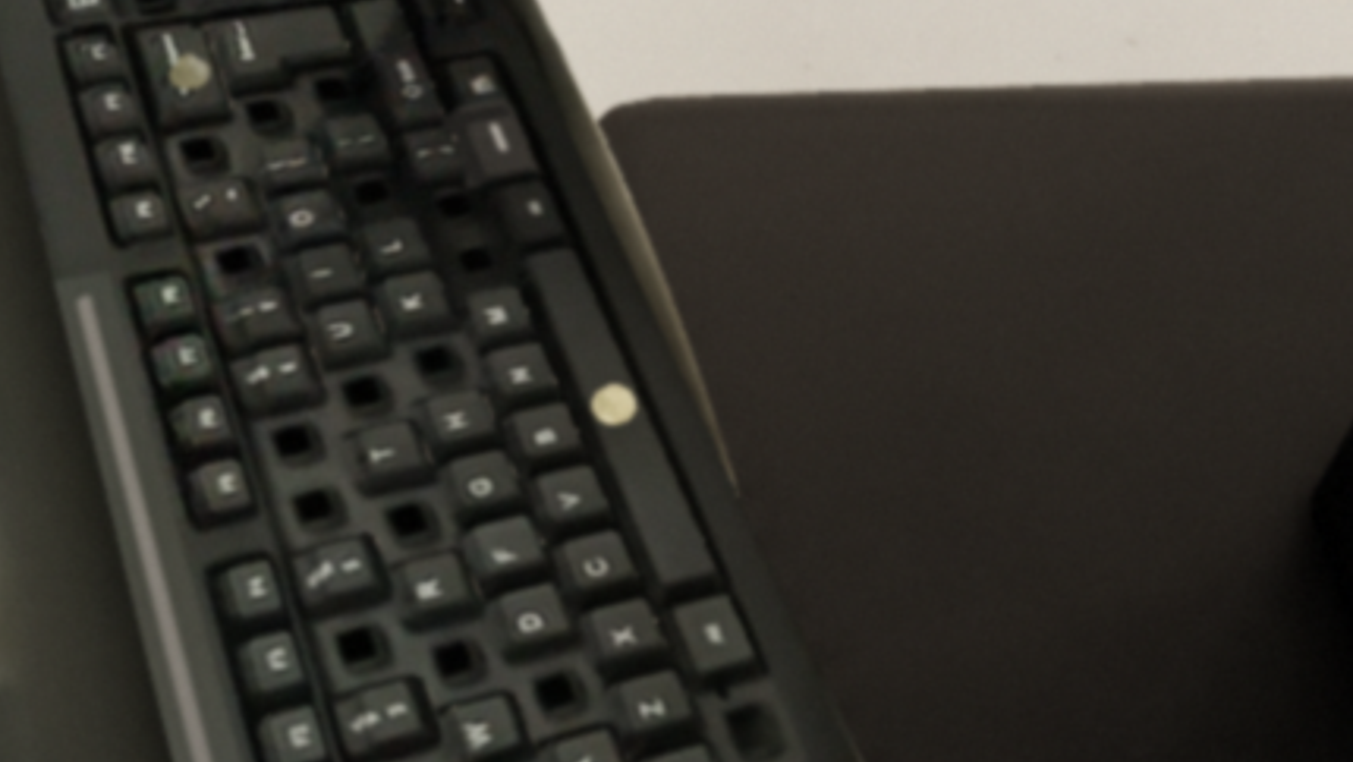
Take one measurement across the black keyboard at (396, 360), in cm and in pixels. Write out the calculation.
Physical span ≈ 14.2 cm
Edges: (91, 437), (644, 298)
Apparent span = √((644 - 91)² + (437 - 298)²) = 570 px
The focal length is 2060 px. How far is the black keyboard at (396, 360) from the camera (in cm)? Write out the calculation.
Depth = focal length × physical span / apparent span = 2060 × 14.2 / 570 = 51.3 cm
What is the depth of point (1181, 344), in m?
0.77
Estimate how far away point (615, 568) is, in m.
0.48
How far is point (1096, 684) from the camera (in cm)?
67.6
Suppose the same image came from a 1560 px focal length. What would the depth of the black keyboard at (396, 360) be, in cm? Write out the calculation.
Depth = focal length × physical span / apparent span = 1560 × 14.2 / 570 = 38.9 cm
